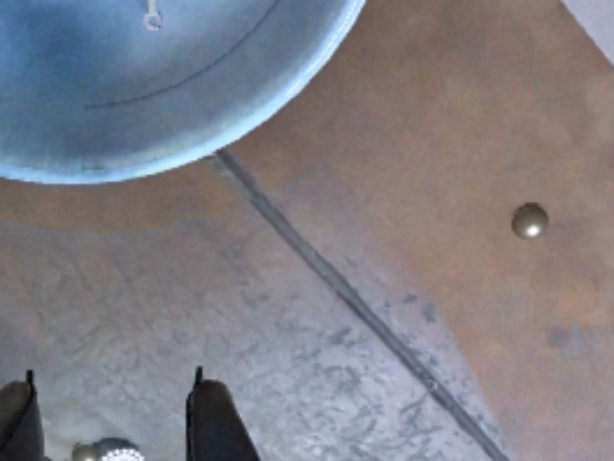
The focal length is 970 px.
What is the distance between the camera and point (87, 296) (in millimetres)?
188

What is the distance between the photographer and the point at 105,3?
0.496 ft

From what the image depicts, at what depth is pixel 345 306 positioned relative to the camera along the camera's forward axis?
0.635ft

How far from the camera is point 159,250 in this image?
0.603 feet

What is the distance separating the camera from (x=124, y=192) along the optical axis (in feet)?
0.580

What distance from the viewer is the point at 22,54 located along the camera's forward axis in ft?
0.490

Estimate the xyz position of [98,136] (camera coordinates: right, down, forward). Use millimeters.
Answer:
(-32, -14, 147)

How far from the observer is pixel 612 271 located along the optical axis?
0.194 m

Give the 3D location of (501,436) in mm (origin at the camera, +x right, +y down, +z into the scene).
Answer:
(42, 45, 214)

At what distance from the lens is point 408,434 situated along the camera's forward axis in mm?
212

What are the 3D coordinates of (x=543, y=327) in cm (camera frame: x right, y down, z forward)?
(4.7, 2.0, 20.0)

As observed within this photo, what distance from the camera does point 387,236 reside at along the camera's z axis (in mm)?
186
